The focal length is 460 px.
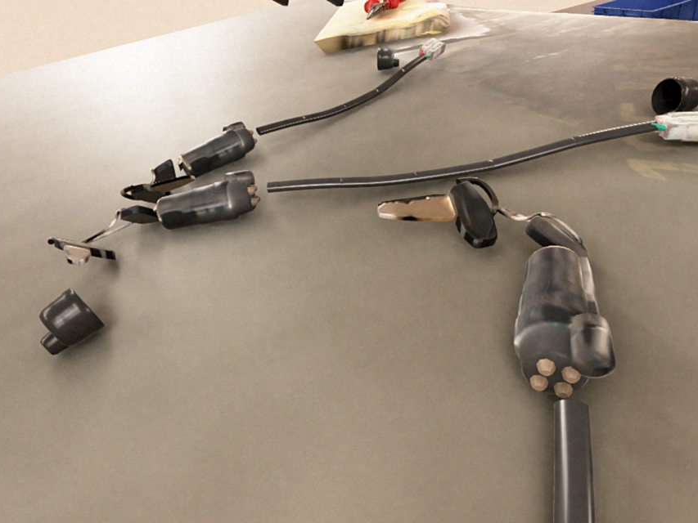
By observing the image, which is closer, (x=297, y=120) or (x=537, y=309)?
(x=537, y=309)

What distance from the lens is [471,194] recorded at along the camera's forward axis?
0.18m

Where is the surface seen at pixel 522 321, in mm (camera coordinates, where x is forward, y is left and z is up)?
(122, -46, -16)

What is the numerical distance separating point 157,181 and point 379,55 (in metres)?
0.24

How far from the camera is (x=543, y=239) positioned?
0.15m

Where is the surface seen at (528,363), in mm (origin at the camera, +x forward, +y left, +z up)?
(114, -44, -25)

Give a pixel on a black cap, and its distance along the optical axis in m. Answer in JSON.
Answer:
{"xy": [66, 332], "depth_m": 0.164}

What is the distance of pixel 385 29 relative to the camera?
1.746 ft

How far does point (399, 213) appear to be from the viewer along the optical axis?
17.3cm

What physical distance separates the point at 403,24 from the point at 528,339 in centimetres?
51.0

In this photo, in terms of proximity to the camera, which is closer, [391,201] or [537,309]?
[537,309]

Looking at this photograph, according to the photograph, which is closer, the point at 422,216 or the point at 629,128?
the point at 422,216

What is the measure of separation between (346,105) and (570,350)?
28.1 cm

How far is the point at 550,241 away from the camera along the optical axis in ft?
0.50

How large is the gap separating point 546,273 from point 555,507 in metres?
0.06

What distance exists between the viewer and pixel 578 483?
0.298 ft

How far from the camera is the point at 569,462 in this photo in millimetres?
94

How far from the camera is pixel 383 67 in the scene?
427 mm

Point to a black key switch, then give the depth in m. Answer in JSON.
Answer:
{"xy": [222, 156], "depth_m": 0.292}
